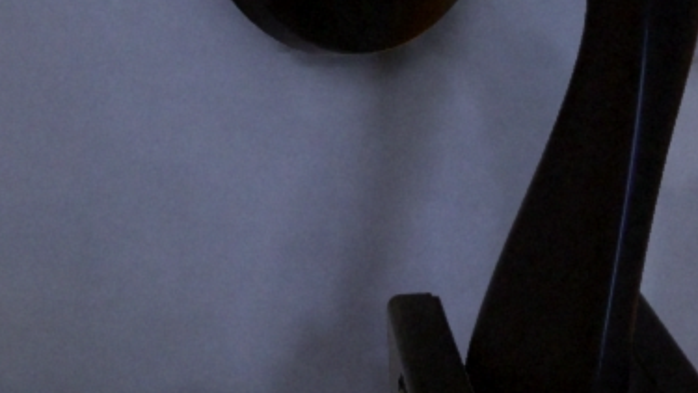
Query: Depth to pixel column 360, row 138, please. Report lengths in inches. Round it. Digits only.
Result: 7
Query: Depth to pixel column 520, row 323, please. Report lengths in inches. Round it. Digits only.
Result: 6
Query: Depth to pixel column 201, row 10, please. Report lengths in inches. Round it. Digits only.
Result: 6
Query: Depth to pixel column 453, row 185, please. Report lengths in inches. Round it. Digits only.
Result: 8
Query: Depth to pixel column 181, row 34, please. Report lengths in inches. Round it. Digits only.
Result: 6
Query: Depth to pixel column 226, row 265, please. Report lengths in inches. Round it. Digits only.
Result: 7
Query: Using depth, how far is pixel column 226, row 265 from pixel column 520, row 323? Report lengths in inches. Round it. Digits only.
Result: 2
